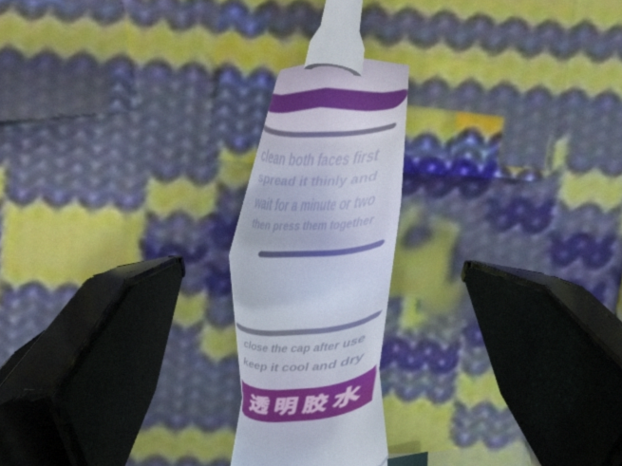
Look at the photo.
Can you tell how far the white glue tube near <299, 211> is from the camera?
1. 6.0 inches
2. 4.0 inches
2
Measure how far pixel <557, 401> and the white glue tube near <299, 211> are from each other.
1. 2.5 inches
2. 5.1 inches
1
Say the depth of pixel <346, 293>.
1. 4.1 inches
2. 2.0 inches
1
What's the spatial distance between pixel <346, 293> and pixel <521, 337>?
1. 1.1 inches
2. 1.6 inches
2
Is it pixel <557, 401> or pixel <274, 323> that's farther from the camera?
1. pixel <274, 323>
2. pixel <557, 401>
1
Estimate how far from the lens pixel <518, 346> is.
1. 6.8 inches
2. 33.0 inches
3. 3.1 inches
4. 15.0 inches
3
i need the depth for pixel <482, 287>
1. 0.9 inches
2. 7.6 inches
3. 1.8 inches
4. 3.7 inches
4
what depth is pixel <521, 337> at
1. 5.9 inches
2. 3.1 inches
2
